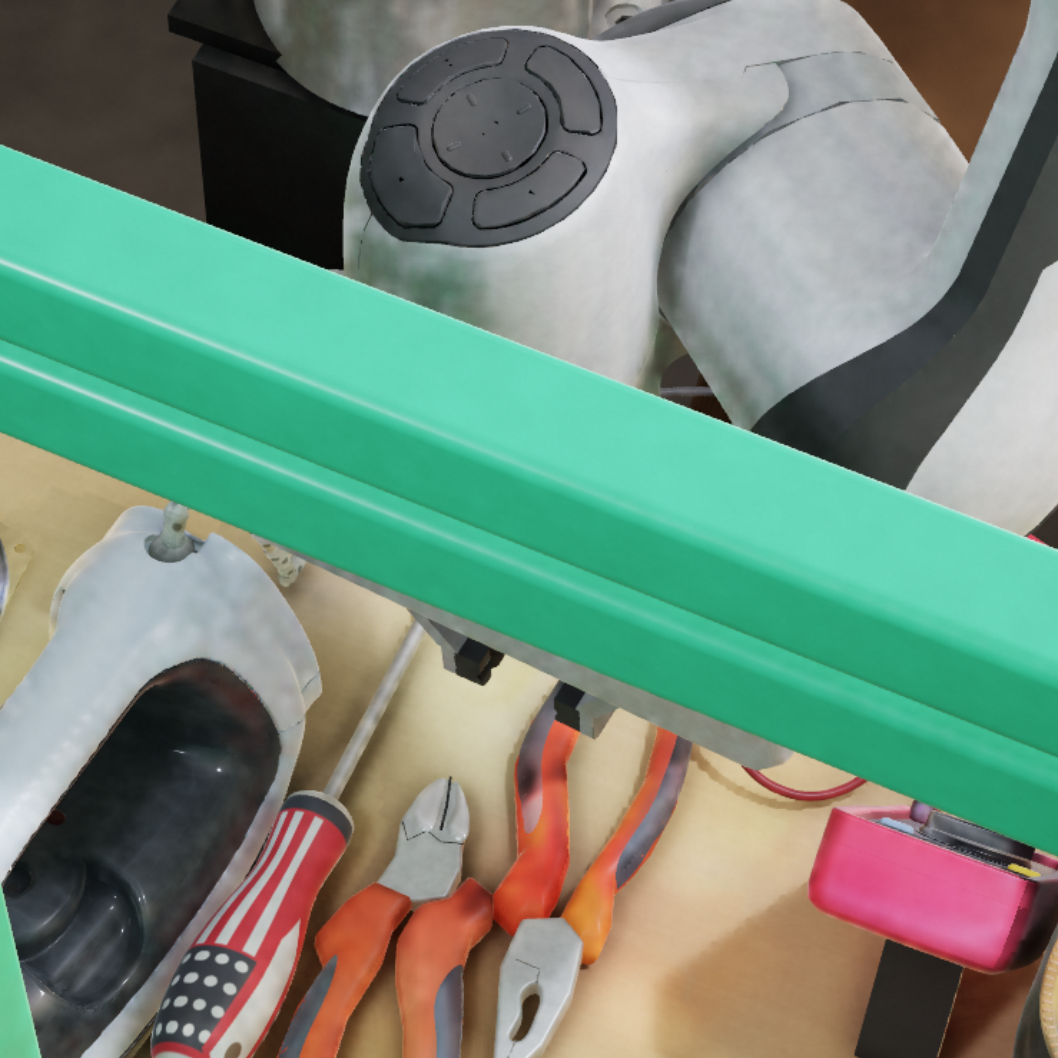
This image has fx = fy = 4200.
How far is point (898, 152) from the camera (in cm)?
115.9
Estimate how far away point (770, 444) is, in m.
0.542
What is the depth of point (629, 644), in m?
0.560
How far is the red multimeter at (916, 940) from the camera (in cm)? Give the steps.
Physical size: about 6.4 cm
Endpoints: (807, 897), (998, 973)
Size in pixels = sqrt((998 - 807)^2 + (973 - 897)^2) = 206 px
Distance = focal length * physical size / size in pixels = 4200 * 6.4 / 206 = 130.5 cm
